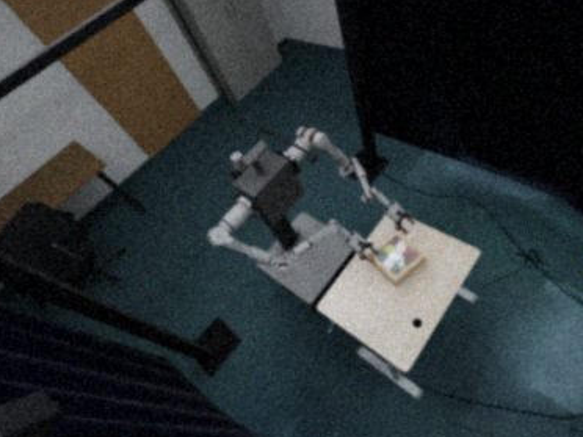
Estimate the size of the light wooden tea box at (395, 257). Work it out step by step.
Physical size ~ 24.3 cm
Opposite edges: (381, 242), (411, 273)
Apparent size = sqrt((411 - 381)**2 + (273 - 242)**2) = 43 px
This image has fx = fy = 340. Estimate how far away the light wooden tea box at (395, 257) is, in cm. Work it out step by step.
Distance from the camera = focal length * physical size / apparent size = 340 * 24.3 / 43 = 192.1 cm
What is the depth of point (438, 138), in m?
3.051
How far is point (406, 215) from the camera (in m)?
1.962
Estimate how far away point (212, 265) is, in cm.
314.5
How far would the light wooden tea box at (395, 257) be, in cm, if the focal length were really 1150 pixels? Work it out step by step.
Distance from the camera = focal length * physical size / apparent size = 1150 * 24.3 / 43 = 649.9 cm
